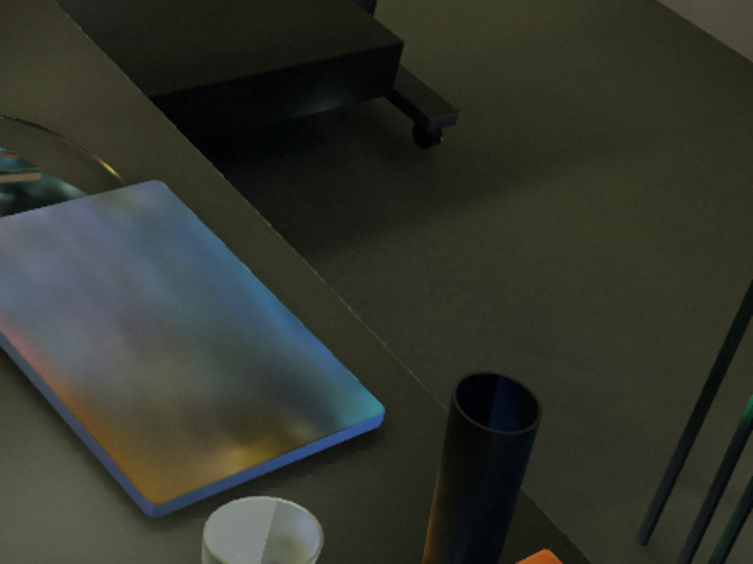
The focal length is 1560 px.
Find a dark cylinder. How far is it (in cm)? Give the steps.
Pixel: (494, 424)
Edges: (439, 464), (524, 478)
Span in pixels = sqrt((524 - 439)^2 + (478 - 464)^2) = 86 px
Actual span: about 4.7 cm
Depth = focal length * actual span / span in pixels = 1560 * 4.7 / 86 = 85.3 cm
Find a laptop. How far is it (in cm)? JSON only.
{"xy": [170, 405], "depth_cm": 106.8}
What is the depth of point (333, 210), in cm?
259.9
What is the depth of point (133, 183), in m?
1.306
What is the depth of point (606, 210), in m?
2.725
